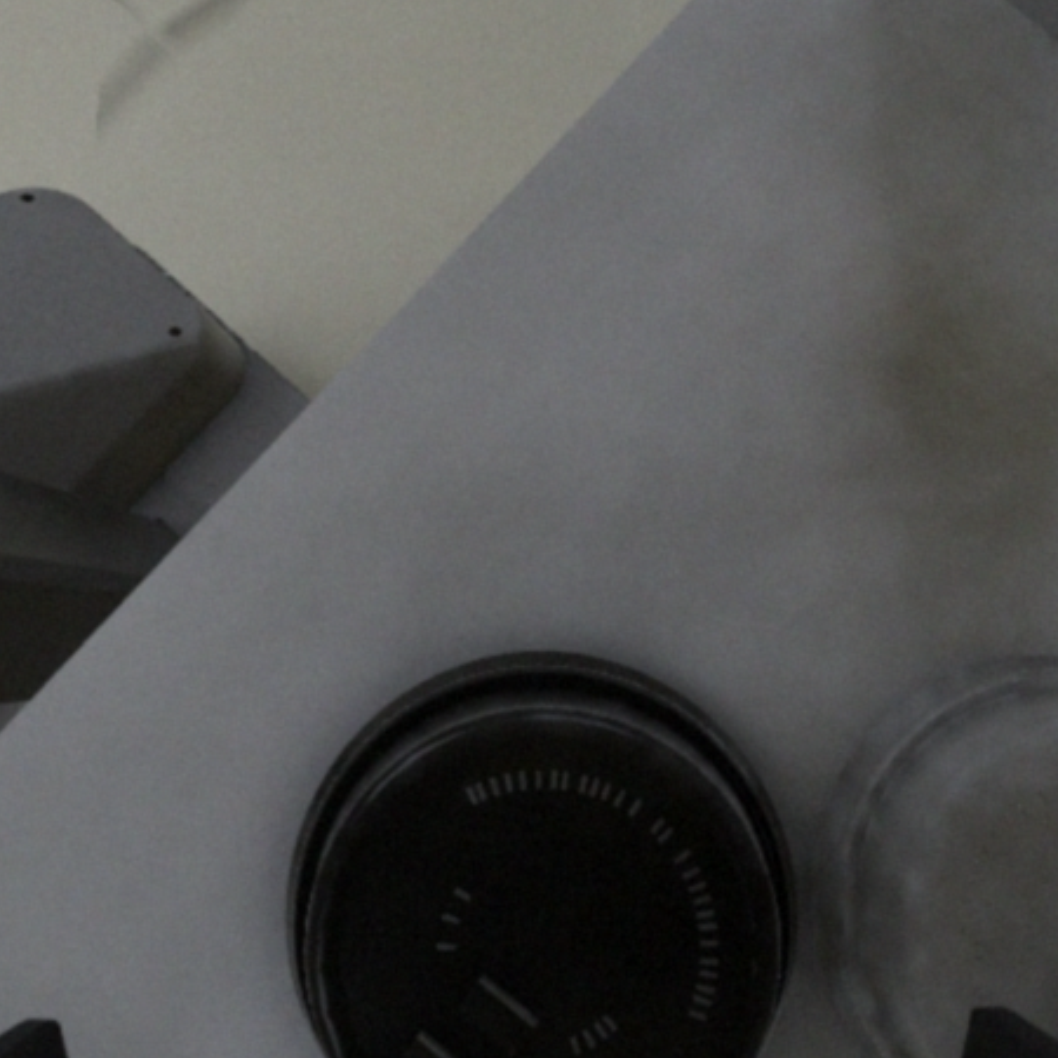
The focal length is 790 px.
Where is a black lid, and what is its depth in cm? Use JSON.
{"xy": [600, 972], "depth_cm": 11.5}
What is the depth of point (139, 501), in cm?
79.7
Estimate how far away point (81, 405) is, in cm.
65.4
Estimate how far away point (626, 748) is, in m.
0.117
